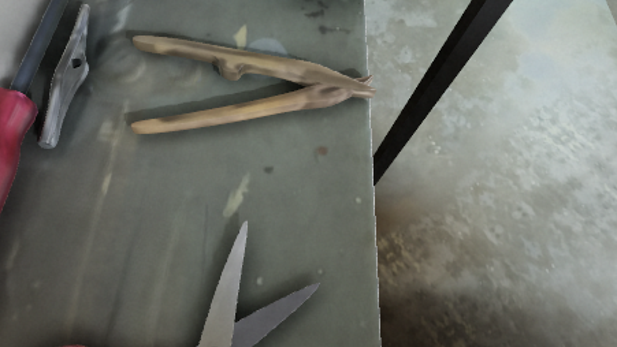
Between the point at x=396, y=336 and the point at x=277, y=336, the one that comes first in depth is the point at x=277, y=336.
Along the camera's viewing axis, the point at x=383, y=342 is 1497 millimeters out.
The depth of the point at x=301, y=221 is 182 millimeters.
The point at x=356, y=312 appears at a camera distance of 171 millimeters.
